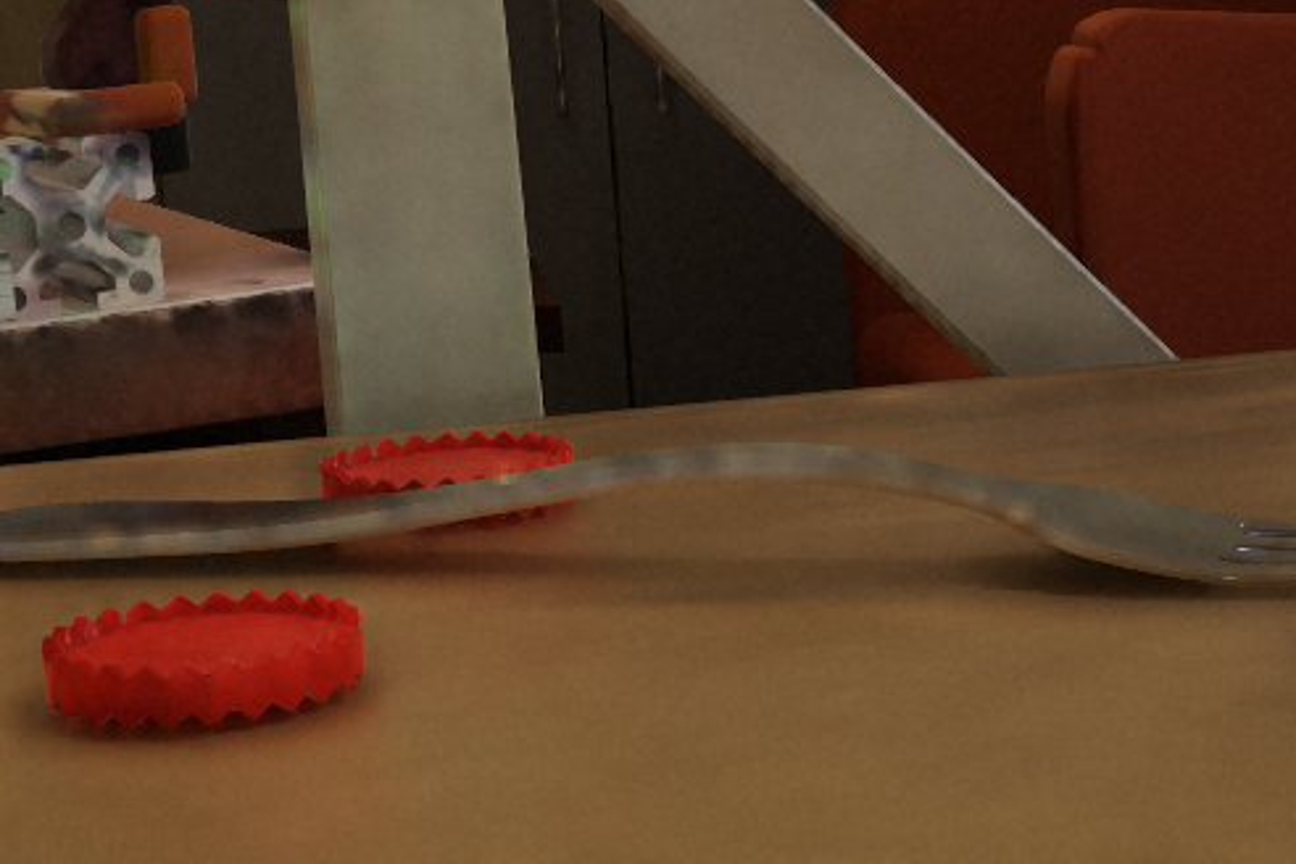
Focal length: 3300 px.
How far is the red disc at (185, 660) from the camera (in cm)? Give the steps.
True size ≈ 3.1 cm
Endpoints: (42, 670), (363, 648)
Size in the image = √((363 - 42)² + (670 - 648)²) = 322 px
Depth = focal length × true size / size in the image = 3300 × 3.1 / 322 = 31.8 cm
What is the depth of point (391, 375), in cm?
51.3
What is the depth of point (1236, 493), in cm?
40.0
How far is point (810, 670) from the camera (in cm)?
32.9
